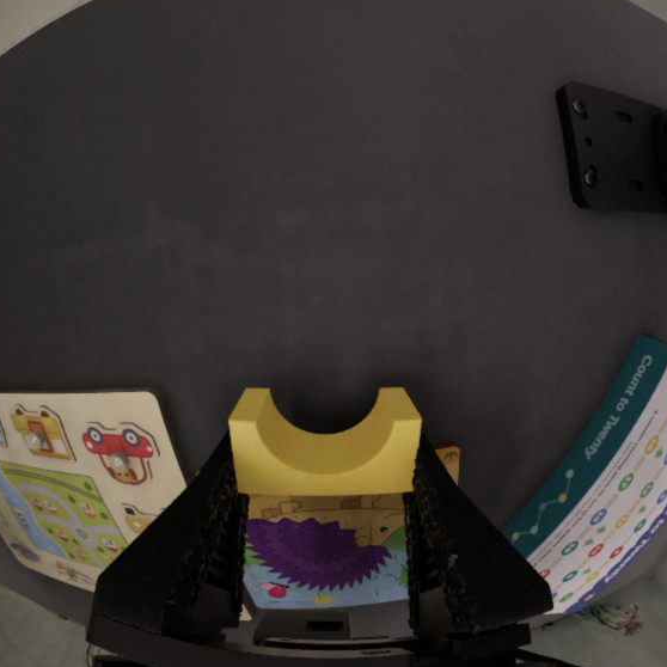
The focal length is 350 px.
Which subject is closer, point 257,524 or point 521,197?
point 521,197

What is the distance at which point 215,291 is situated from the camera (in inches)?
5.96

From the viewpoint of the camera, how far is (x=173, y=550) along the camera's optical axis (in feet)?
0.21

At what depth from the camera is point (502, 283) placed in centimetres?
15.2

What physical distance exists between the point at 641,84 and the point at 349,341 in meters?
0.25

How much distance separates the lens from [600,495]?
0.15 m

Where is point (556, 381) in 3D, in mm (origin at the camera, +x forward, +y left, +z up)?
(166, -124, -28)

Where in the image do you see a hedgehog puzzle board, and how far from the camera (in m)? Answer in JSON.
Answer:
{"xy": [257, 599], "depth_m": 0.204}

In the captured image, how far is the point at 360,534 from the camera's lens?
184 millimetres

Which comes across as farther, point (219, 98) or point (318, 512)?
point (318, 512)

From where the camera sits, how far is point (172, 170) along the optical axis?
136 mm

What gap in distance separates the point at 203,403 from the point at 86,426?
0.08 m

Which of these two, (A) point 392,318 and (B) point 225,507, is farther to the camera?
(A) point 392,318

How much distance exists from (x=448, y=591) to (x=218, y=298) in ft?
0.47

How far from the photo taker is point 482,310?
155 mm

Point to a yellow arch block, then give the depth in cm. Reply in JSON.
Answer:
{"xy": [276, 464], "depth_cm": 10.2}

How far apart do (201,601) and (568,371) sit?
19.8 centimetres

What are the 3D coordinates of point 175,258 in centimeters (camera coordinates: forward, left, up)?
(14.7, 7.3, 3.4)

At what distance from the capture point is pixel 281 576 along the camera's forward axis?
0.639 ft
